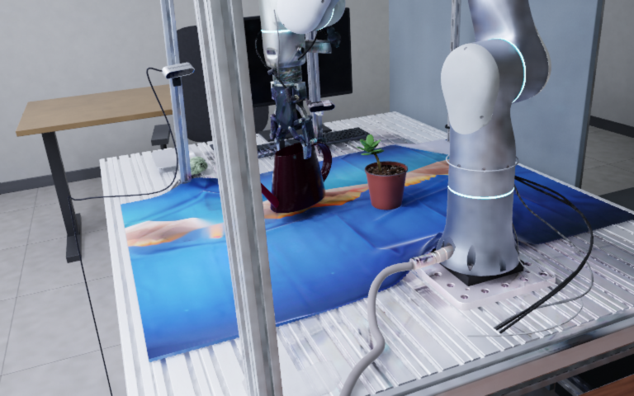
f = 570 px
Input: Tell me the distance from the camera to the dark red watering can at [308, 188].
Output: Approx. 5ft
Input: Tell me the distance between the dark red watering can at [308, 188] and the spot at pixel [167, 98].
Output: Approx. 6ft
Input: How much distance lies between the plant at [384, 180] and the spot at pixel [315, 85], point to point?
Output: Approx. 2ft
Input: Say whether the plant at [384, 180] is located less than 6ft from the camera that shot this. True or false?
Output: True
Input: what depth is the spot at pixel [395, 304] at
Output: Approx. 4ft
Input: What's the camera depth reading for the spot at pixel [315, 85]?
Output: Approx. 6ft
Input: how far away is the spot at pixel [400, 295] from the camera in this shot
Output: Approx. 4ft
